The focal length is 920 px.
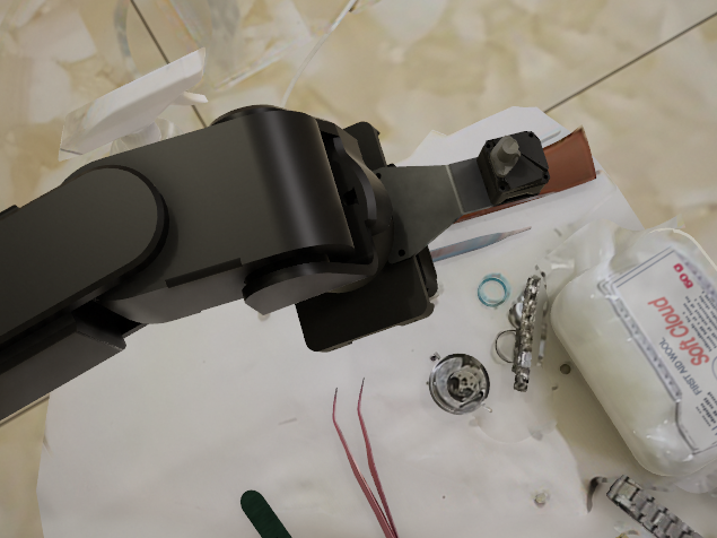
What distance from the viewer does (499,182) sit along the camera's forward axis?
0.415 metres

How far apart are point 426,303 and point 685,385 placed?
0.548 ft

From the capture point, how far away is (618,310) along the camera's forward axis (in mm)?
511

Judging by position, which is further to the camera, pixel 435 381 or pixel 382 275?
pixel 435 381

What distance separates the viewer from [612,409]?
51.5cm

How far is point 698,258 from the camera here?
51.7 cm

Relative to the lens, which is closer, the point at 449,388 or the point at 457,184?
the point at 457,184

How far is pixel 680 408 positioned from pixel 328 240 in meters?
0.251

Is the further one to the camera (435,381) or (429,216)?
(435,381)

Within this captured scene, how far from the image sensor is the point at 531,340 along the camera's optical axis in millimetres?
540

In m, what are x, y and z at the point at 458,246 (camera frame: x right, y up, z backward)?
(0.061, 0.013, -0.558)

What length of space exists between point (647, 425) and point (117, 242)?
307 mm

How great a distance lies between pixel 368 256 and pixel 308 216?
0.166 feet

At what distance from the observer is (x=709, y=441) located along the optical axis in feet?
1.619

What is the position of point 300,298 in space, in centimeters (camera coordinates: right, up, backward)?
(-2.5, -1.3, -39.2)

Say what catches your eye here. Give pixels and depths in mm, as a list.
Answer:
- silver bracelet watch (658, 522): 518 mm
- teal strap wristwatch (270, 530): 532 mm
- pink tweezers (387, 531): 526 mm
- open watch case (449, 388): 542 mm

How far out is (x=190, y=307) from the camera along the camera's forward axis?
38.7 cm

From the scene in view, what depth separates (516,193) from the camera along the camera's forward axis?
0.425m
